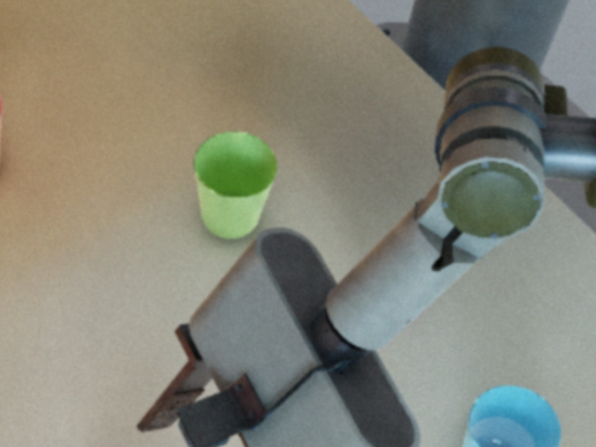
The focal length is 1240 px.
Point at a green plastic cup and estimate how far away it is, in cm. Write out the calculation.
Position in the image: (237, 194)
Edges: (230, 132), (246, 234)
Span in pixels = √((246 − 230)² + (234 − 132)²) = 103 px
Physical span ≈ 9.6 cm
Depth = focal length × physical span / span in pixels = 1240 × 9.6 / 103 = 115.6 cm
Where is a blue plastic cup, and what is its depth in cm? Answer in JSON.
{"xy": [519, 415], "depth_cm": 103.9}
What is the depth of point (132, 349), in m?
1.105
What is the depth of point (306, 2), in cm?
132.3
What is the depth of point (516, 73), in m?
0.627
